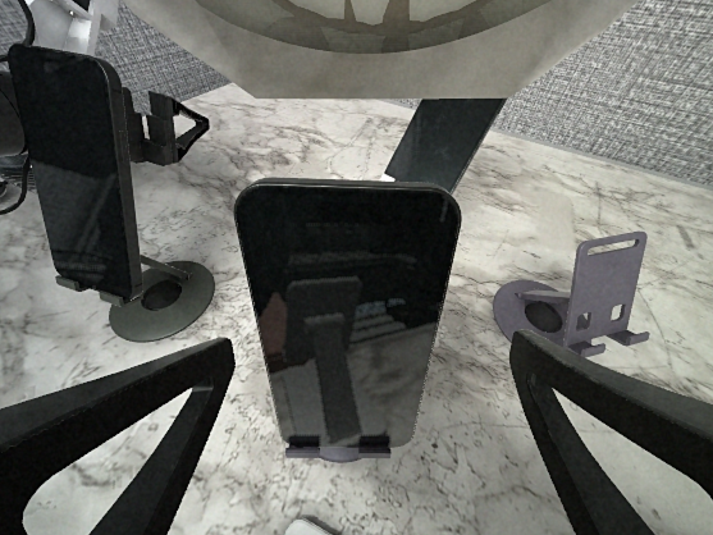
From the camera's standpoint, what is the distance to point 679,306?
0.265 m

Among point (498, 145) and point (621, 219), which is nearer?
point (621, 219)

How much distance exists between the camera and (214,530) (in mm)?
173

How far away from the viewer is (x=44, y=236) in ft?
1.026

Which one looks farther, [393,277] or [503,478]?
[503,478]

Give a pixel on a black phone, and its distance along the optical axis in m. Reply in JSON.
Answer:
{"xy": [87, 152], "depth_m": 0.165}

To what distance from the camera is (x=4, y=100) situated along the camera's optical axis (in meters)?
0.196

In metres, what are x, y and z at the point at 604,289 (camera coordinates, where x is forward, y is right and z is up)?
(0.188, 0.173, -0.015)

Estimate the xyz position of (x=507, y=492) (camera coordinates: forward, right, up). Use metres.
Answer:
(0.182, 0.097, -0.143)

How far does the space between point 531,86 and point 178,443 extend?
24.67 inches

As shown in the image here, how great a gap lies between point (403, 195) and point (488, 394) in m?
0.201

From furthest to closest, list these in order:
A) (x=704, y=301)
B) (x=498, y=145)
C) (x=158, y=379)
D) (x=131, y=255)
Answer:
1. (x=498, y=145)
2. (x=704, y=301)
3. (x=131, y=255)
4. (x=158, y=379)

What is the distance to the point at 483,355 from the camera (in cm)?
23.5

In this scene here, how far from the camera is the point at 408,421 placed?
14.4 cm

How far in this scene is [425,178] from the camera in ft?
0.842

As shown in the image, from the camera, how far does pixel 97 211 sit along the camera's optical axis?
0.179 meters

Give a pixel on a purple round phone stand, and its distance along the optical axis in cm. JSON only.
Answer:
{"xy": [603, 278], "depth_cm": 18.4}

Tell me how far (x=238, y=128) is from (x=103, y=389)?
508 mm

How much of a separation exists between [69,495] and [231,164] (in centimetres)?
36.1
